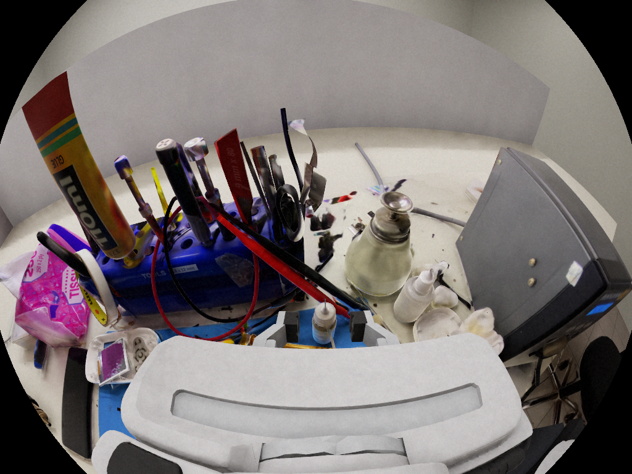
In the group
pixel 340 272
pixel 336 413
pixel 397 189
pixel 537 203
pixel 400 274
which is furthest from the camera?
pixel 397 189

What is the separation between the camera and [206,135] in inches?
22.53

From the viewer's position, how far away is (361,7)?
1.278 feet

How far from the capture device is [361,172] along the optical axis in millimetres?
460

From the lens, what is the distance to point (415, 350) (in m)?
0.104

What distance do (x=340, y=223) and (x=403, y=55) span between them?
62.0 cm

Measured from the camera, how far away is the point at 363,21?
1.396 ft

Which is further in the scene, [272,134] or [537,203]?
[272,134]

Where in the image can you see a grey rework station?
[513,224]

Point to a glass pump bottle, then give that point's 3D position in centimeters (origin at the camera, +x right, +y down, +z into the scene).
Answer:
[388,274], at (7.7, 4.0, 23.0)

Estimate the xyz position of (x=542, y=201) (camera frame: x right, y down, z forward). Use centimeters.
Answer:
(20.4, -3.2, 12.9)

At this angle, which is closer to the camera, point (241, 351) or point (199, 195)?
point (241, 351)

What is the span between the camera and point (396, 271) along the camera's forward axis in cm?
23.0

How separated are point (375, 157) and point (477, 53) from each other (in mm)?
696

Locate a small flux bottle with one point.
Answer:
[318,334]

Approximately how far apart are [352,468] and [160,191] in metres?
0.219

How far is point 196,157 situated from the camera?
12.8 centimetres

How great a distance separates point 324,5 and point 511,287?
72.0 centimetres

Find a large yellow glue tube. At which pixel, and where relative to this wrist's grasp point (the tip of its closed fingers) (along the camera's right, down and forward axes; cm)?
[111,221], offset (-15.8, -7.2, -4.4)

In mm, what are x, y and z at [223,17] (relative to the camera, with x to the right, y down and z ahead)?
(-233, -554, 346)

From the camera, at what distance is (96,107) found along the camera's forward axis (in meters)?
0.365
